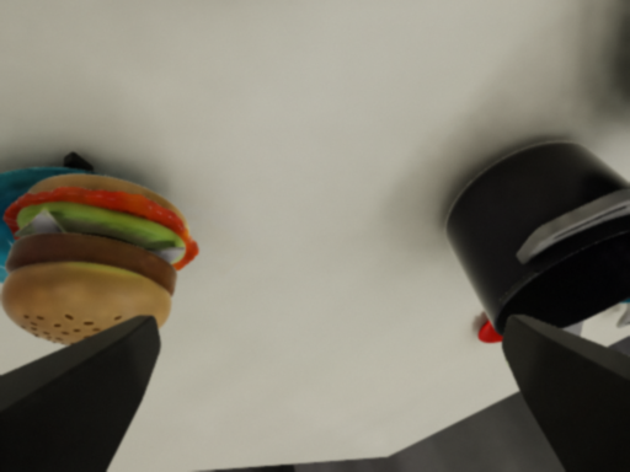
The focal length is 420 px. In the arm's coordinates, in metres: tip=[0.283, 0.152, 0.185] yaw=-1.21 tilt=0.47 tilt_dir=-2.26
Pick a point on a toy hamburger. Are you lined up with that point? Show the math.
Toy hamburger: at (107, 267)
Going straight down, the gripper lands at: (254, 74)
Offset right in the image ~ -0.069 m
Offset up in the image ~ -0.034 m
Image right, in the arm's axes = (cos(yaw), sin(yaw)) = (cos(-1.21), sin(-1.21)) = (0.353, -0.936)
Image up, in the arm's axes = (-sin(yaw), cos(yaw)) = (0.936, 0.353)
Move = offset right * image right + offset up * image up = -0.069 * (0.353, -0.936) + (-0.034) * (0.936, 0.353) = (-0.056, 0.053) m
Target = tip + move = (0.283, 0.152) + (-0.056, 0.053) = (0.227, 0.205) m
Distance to move = sqrt((-0.056)**2 + 0.053**2) = 0.077 m
Lined up (within 0.02 m)? 0.077 >= 0.02, so no
